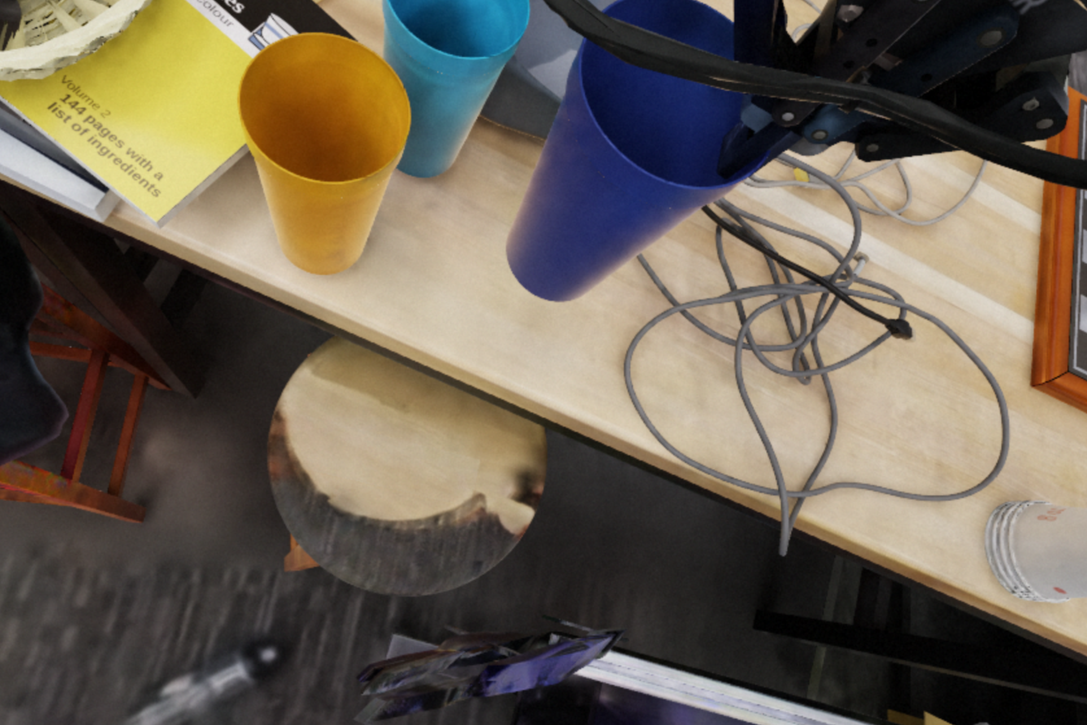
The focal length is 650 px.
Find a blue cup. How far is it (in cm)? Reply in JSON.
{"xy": [439, 36], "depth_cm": 45.3}
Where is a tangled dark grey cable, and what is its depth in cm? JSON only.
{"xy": [756, 291], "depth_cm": 48.3}
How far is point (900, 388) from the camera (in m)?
0.588
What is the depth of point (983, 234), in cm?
66.2
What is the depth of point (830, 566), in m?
1.667
